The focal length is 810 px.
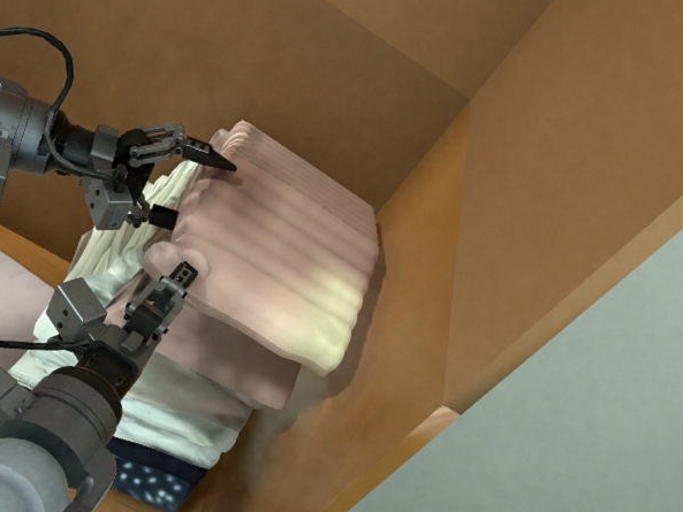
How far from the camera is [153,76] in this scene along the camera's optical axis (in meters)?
1.120

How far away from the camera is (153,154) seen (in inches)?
32.66

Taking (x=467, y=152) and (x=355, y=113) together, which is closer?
(x=467, y=152)

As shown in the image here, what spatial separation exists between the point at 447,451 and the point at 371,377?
0.767m

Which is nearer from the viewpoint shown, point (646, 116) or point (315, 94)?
point (646, 116)

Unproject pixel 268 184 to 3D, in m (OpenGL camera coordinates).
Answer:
(-0.081, 0.080, -0.911)

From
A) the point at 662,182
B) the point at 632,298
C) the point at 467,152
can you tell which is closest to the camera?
the point at 662,182

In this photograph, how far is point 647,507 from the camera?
1532mm

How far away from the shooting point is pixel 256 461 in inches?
41.29

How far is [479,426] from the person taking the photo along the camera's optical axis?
1.473 meters

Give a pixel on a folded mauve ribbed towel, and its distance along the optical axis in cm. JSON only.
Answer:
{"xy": [283, 291], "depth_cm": 82.7}

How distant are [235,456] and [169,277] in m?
0.493

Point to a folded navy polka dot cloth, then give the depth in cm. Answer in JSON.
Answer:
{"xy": [145, 488], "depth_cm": 110.6}

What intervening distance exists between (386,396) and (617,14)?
1.362ft

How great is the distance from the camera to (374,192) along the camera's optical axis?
1.173 m

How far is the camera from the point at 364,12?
40.18 inches

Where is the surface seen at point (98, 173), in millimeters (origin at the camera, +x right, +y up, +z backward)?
(-231, 79, -776)

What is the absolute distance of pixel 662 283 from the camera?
122.3 centimetres

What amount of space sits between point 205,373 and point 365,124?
0.409 m
